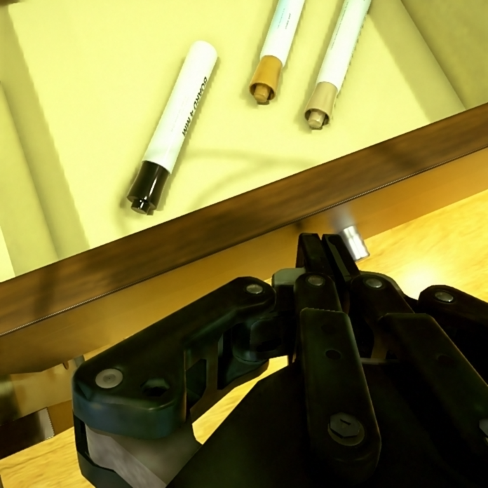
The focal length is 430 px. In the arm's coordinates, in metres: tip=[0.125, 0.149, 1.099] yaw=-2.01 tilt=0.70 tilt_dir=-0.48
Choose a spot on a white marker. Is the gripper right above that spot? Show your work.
White marker: at (347, 39)
Going straight down, the gripper lands at: (228, 343)
Offset right in the picture ≈ 0.036 m
Offset up in the picture ≈ 0.163 m
Picture right, in the arm's axes = (cos(yaw), sin(yaw)) = (cos(-2.01), sin(-2.01)) = (-0.425, -0.905)
Picture up, in the arm's axes = (-sin(yaw), cos(yaw)) = (0.905, -0.425)
Move = offset right × picture right + offset up × picture up = 0.036 × (-0.425, -0.905) + 0.163 × (0.905, -0.425) = (0.132, -0.102) m
Target = tip + move = (0.125, 0.149) + (0.132, -0.102) = (0.257, 0.047) m
Length of the move = √(0.132² + (-0.102)²) = 0.167 m
Lined up (within 0.02 m)? 0.167 ≥ 0.02, so no
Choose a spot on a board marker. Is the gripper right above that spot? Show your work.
Board marker: at (182, 100)
Going straight down, the gripper lands at: (228, 343)
Offset right in the picture ≈ -0.067 m
Offset up in the picture ≈ 0.108 m
Picture right, in the arm's axes = (cos(yaw), sin(yaw)) = (cos(-2.01), sin(-2.01)) = (-0.425, -0.905)
Picture up, in the arm's axes = (-sin(yaw), cos(yaw)) = (0.905, -0.425)
Move = offset right × picture right + offset up × picture up = -0.067 × (-0.425, -0.905) + 0.108 × (0.905, -0.425) = (0.126, 0.015) m
Target = tip + move = (0.125, 0.149) + (0.126, 0.015) = (0.251, 0.164) m
Length of the move = √(0.126² + 0.015²) = 0.127 m
Lined up (within 0.02 m)? 0.127 ≥ 0.02, so no
